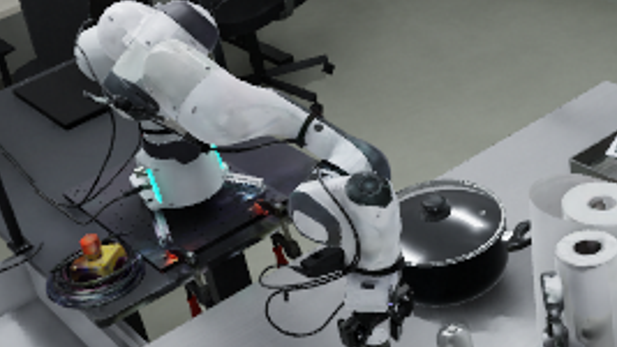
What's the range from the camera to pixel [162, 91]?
Depth: 1.87 m.

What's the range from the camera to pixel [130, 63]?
Depth: 1.96 m.

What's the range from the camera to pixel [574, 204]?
Depth: 1.82 m.

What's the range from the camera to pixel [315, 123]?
Depth: 1.88 m.

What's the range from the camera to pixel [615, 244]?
Depth: 1.72 m.

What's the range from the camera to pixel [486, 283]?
Depth: 2.10 m.

